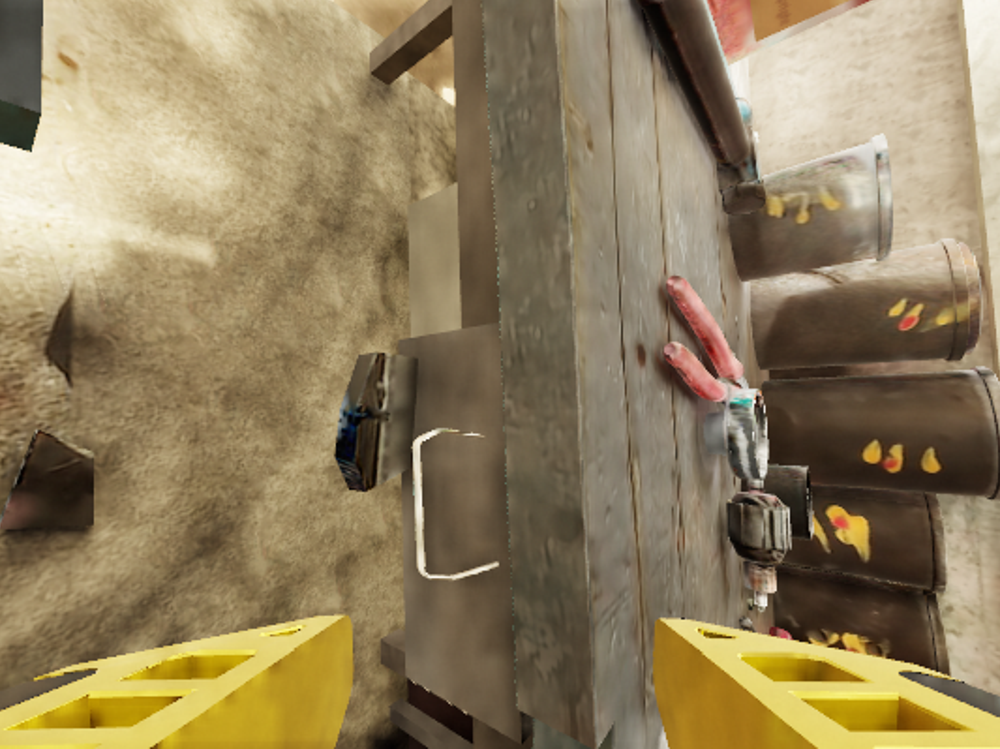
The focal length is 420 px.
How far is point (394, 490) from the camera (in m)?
0.96
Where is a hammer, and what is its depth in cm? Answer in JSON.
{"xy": [745, 196], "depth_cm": 34.5}
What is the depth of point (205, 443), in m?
0.68
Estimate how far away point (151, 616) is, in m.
0.62
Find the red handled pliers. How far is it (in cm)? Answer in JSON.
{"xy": [713, 346], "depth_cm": 27.5}
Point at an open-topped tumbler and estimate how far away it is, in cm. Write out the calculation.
Location: (858, 216)
Opposite edges: (804, 163), (820, 268)
Apparent size = sqrt((820 - 804)^2 + (268 - 163)^2) = 106 px
Actual size ≈ 9.2 cm
Distance = focal length * actual size / apparent size = 420 * 9.2 / 106 = 36.5 cm
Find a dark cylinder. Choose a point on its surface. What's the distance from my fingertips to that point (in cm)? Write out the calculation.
Where the fingertips would meet: at (502, 657), depth ≈ 7.7 cm
Dark cylinder: at (910, 415), depth ≈ 39.2 cm
Ahead = object depth - fingertip depth = 39.2 - 7.7 = 31.5 cm
Right of the fingertips ≈ 36.9 cm
Down from the fingertips ≈ -1.3 cm
Total distance = sqrt(ahead^2 + right^2 + down^2) = sqrt(31.5^2 + 36.9^2 + (-1.3)^2) = 48.5 cm
